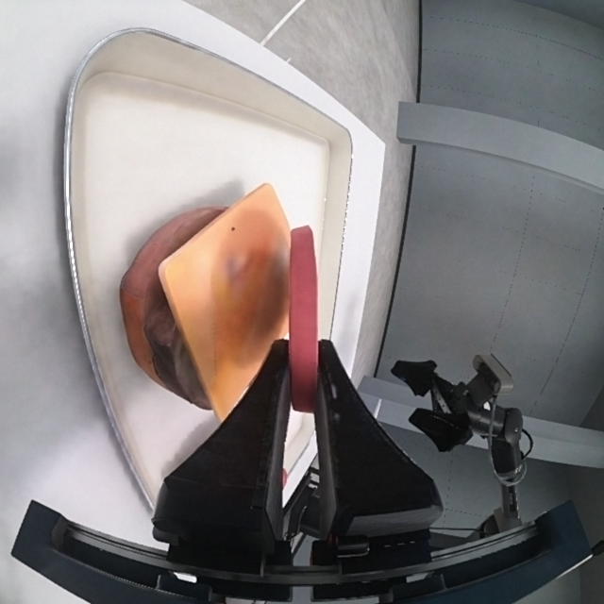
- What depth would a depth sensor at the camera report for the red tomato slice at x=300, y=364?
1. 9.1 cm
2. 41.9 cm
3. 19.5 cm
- 1
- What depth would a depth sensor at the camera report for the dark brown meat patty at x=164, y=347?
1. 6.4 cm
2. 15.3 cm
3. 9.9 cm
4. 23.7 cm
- 3
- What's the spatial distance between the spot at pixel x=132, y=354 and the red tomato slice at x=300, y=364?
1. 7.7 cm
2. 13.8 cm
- 1
